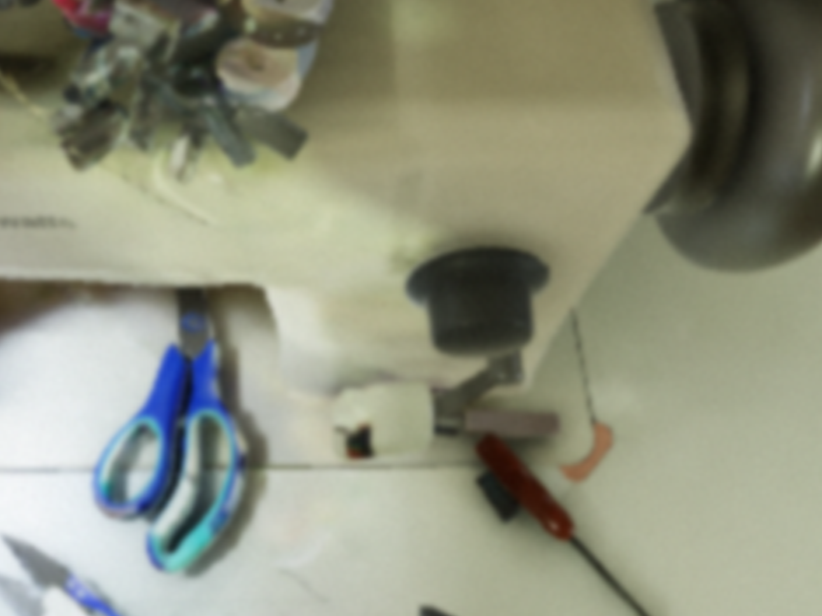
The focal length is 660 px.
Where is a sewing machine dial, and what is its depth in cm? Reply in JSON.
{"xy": [473, 281], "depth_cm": 23.0}
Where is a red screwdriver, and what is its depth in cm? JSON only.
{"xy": [557, 530], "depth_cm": 33.0}
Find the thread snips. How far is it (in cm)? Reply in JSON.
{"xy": [54, 593], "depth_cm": 32.9}
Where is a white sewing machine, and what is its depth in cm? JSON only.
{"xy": [575, 99], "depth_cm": 18.4}
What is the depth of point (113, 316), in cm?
40.2
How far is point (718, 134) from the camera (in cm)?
20.8
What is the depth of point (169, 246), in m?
0.229
